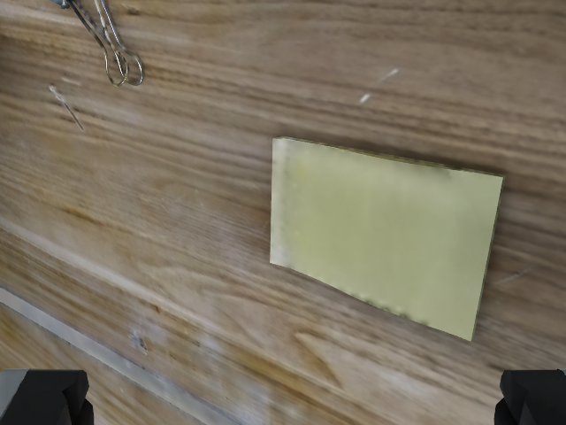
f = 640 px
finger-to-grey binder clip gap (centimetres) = 32.1
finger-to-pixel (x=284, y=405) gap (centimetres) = 27.7
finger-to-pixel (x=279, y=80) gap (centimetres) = 20.4
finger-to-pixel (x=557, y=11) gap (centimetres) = 16.8
